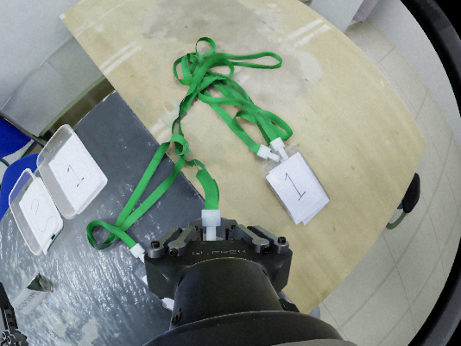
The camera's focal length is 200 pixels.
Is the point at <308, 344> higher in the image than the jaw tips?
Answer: No.
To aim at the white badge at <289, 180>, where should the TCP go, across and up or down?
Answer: Move 138 millimetres right and 34 millimetres up.
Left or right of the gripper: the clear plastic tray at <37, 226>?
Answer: I'm going with left.
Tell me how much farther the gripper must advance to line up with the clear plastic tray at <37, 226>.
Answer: 109 millimetres or so.
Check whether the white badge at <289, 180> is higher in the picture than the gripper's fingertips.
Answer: Yes.
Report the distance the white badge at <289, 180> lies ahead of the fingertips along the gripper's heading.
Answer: Approximately 92 millimetres.
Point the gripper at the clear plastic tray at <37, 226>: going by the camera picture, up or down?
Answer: I'd say down.
